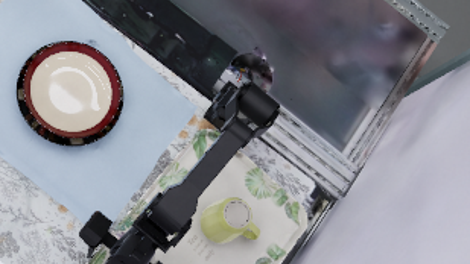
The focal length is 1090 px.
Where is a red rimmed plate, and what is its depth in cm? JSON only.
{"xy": [84, 93], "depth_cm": 225.8}
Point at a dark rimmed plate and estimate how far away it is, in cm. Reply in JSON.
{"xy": [70, 143], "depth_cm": 221.2}
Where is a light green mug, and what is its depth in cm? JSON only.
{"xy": [219, 225], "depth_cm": 215.6}
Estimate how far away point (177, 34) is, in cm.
237.5
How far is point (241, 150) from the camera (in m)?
2.322
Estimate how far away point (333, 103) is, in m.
2.412
